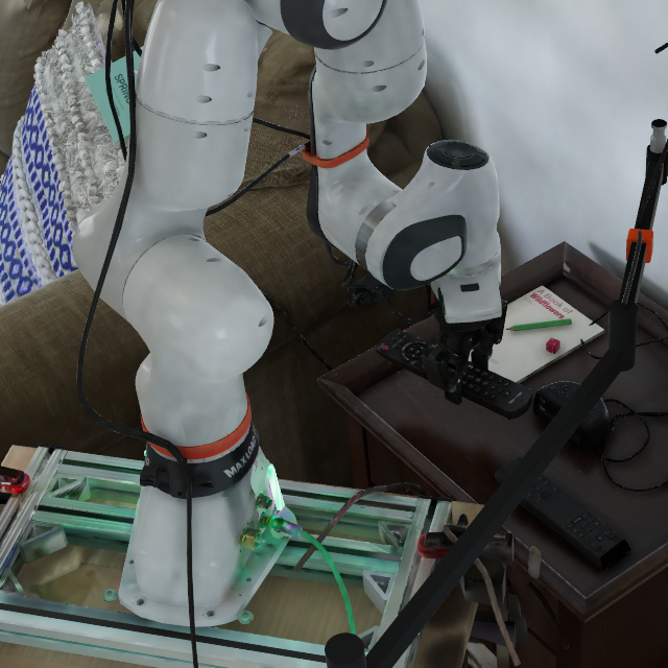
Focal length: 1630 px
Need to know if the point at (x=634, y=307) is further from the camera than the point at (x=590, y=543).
Nope.
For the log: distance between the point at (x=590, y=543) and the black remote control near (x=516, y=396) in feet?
Roughly 0.7 feet.
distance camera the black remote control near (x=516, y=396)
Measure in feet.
Roughly 6.4 feet.
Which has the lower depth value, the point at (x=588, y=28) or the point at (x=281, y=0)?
The point at (x=281, y=0).
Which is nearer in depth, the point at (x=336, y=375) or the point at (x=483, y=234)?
The point at (x=483, y=234).
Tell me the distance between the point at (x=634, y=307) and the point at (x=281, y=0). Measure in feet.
Roughly 1.4 feet.
